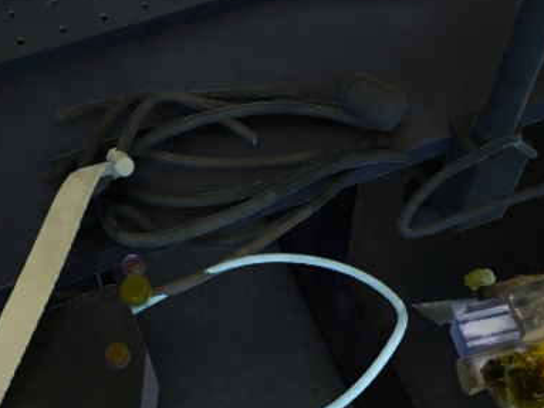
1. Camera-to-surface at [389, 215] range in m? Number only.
1.262
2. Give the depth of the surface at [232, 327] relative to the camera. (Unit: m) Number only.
1.158
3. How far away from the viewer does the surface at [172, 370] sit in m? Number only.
1.123
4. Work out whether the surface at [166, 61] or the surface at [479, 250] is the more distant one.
surface at [479, 250]
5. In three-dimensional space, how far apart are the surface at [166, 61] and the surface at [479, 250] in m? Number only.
0.875
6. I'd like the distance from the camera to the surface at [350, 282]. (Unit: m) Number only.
1.197
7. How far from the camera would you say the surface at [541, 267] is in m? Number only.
1.205
